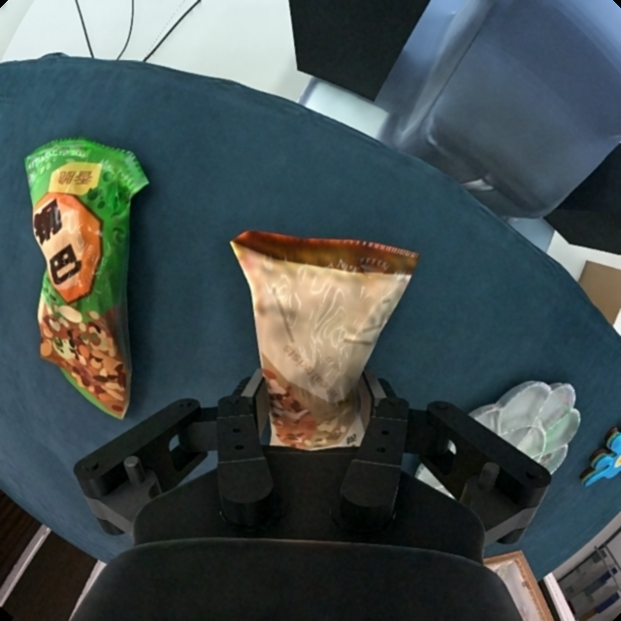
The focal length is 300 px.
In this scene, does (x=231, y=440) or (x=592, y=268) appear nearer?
(x=231, y=440)

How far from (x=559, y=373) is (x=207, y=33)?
112.8 centimetres

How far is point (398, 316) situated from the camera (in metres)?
0.16

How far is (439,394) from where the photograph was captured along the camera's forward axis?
0.590 feet

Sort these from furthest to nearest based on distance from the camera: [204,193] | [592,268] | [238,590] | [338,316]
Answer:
[592,268]
[204,193]
[338,316]
[238,590]

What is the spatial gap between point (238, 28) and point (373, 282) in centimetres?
100.2

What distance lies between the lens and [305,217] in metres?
0.15

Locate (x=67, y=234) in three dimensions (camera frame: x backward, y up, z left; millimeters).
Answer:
(-114, 39, 124)

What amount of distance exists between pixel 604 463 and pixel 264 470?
16.38 inches

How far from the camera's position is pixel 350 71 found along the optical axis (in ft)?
1.09

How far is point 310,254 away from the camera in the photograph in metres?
0.11

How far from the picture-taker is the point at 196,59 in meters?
0.63

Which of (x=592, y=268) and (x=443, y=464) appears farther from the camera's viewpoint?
(x=592, y=268)

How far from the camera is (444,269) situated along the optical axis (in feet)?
0.51

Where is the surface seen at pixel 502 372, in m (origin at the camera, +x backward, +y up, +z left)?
(-0.175, -0.043, -0.133)

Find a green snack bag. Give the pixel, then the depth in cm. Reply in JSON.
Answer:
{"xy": [79, 340], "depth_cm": 14.3}

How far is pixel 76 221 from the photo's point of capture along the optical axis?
0.12 metres

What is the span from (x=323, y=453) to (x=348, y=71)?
0.47 m
